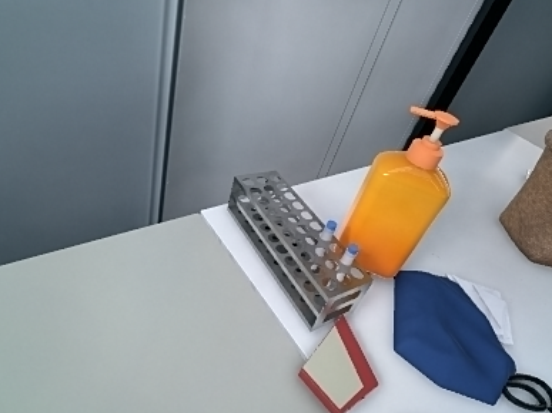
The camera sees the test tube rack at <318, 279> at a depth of 48.9 cm.
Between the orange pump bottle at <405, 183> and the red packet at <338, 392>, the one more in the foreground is the red packet.
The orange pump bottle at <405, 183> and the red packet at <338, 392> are 29.2 cm apart.
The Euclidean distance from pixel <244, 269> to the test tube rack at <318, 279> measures 13.5 cm.
